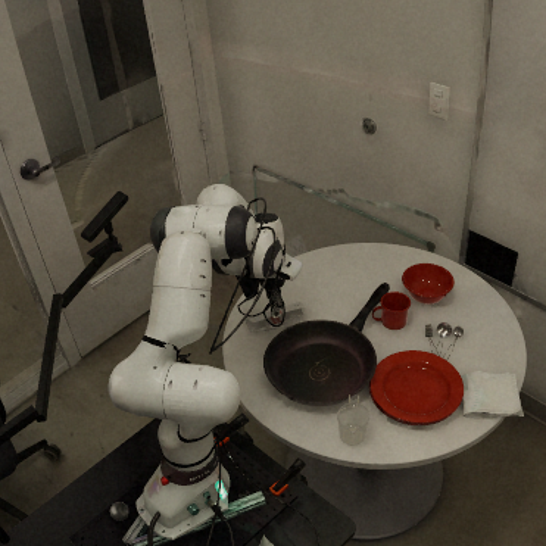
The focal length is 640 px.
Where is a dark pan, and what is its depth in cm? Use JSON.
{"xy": [340, 365], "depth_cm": 178.7}
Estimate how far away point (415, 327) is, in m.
1.865
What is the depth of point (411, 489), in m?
2.284
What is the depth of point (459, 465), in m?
2.351
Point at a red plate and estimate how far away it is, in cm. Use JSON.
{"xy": [399, 392], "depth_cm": 168.6}
